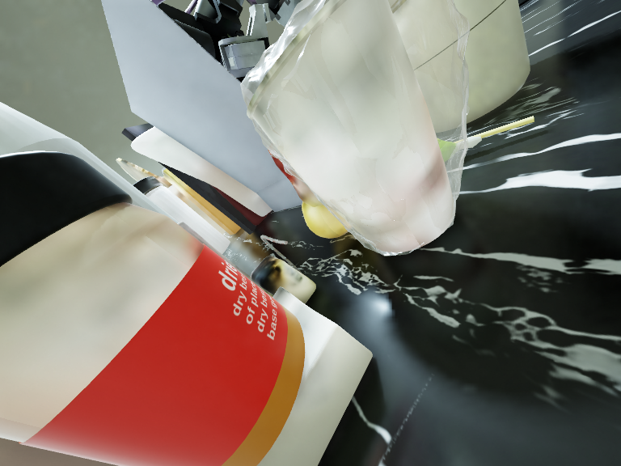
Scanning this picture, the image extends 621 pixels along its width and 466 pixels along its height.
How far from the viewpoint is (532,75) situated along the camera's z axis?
19.4cm

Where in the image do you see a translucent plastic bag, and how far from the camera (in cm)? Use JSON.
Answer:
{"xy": [368, 141], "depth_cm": 9.7}

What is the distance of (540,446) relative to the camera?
0.201ft

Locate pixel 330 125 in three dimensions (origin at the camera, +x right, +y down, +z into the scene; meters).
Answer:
(0.009, -0.048, 0.094)

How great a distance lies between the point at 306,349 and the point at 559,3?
1.648ft

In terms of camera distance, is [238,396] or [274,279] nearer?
[238,396]

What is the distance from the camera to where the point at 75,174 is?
6.1 centimetres

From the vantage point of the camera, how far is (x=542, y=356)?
73mm

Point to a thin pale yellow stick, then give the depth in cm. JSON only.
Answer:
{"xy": [476, 138], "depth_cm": 16.0}

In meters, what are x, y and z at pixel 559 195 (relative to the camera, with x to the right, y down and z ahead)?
(0.127, -0.019, 0.106)

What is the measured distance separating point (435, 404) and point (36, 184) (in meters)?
0.14

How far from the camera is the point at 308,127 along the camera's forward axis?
0.10m

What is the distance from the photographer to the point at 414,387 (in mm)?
90

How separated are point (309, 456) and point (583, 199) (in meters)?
0.17

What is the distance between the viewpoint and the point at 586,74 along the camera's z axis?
152mm

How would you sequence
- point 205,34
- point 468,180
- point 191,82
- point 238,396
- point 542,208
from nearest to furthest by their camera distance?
1. point 238,396
2. point 542,208
3. point 468,180
4. point 191,82
5. point 205,34

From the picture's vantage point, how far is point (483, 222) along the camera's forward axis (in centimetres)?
12.3

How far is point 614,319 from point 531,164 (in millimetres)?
100

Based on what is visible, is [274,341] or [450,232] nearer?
[274,341]
